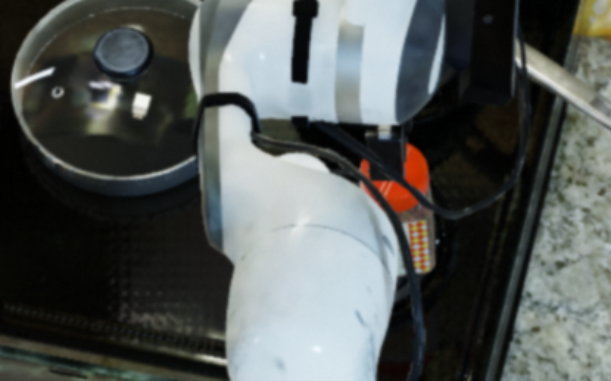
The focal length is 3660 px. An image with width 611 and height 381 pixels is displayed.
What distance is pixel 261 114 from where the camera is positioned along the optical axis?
267.1 cm

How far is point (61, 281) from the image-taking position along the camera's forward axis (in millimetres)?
3154

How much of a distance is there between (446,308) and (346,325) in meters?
0.730

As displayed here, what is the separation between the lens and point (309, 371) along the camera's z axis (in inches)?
94.01

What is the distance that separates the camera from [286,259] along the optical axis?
242.6 cm

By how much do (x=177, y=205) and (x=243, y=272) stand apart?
2.455 feet

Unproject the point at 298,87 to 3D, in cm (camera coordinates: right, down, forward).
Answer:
(-0.5, -7.5, 264.5)

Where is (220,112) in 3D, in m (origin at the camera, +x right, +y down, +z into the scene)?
(-0.060, -0.055, 2.585)

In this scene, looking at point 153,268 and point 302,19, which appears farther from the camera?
point 153,268

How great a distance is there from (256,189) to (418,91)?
0.202 m

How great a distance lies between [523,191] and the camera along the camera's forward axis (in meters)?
3.171

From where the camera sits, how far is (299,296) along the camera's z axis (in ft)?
7.877

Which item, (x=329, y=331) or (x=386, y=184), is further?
(x=386, y=184)

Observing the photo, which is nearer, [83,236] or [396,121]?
[396,121]

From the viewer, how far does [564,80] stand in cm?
309.7

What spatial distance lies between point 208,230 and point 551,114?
0.741 meters

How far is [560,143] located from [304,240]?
86.3cm

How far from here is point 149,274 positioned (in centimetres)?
315.4

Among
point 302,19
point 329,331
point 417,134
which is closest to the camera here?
point 329,331

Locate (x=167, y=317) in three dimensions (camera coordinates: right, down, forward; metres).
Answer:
(-0.118, 0.108, 3.131)

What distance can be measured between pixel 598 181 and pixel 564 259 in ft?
0.279

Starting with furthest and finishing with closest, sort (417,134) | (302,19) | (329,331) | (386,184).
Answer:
1. (417,134)
2. (386,184)
3. (302,19)
4. (329,331)

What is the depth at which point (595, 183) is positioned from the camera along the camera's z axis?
10.640 ft
